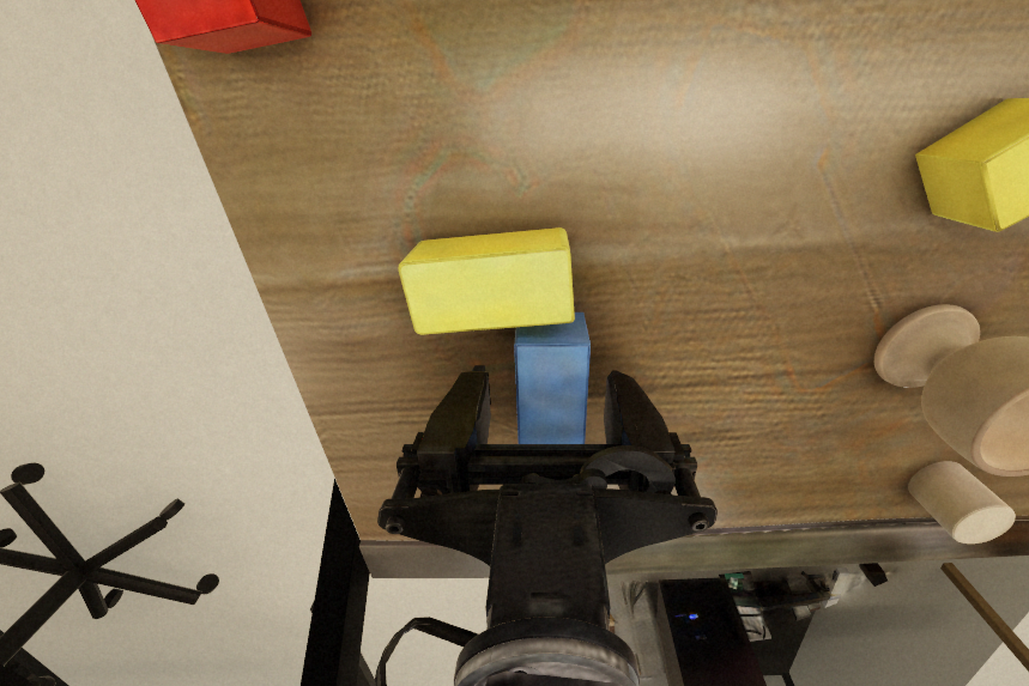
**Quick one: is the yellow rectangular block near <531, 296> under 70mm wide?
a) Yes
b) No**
a)

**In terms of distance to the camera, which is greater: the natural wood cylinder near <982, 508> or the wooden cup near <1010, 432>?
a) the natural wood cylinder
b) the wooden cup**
a)

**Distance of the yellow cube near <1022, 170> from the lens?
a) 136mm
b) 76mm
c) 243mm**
a)

